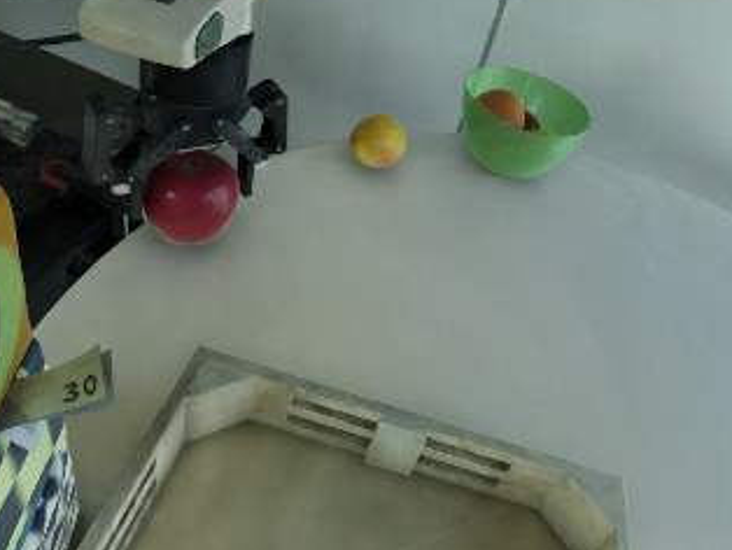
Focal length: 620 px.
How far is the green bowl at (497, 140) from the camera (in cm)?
73.1
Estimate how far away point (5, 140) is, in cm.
65.1
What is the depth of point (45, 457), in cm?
27.2
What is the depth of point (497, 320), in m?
0.547
